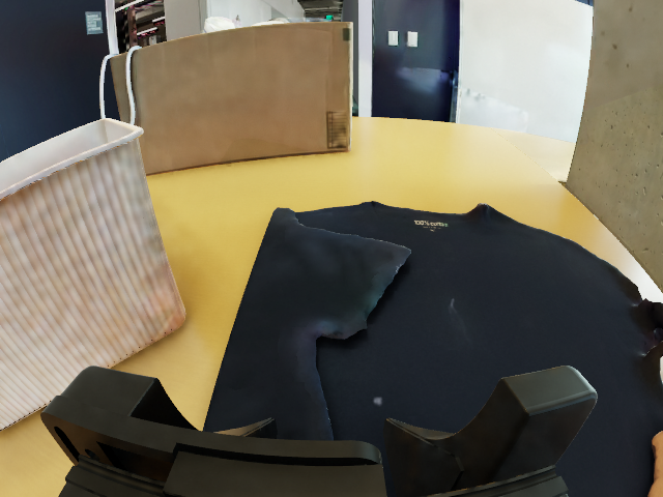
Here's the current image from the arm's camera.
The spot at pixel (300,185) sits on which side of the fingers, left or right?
left

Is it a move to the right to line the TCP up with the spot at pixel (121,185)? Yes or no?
no

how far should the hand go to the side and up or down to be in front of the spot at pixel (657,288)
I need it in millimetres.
right: 418 mm, up: 3 mm

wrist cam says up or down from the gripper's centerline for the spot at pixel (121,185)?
up

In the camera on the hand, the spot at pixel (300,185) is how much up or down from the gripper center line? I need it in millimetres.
up: 67 mm

